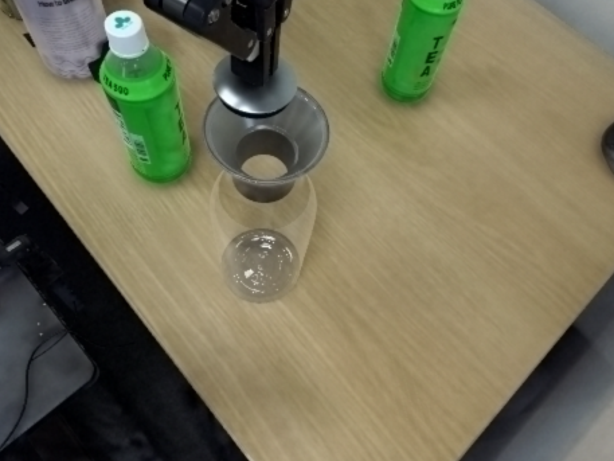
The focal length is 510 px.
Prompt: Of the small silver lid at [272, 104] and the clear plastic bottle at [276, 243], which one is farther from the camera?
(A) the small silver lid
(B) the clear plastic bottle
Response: (B)

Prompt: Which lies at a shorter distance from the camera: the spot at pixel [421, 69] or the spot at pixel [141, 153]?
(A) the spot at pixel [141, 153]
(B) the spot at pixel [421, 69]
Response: (A)

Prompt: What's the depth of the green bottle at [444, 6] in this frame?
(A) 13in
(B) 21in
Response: (B)

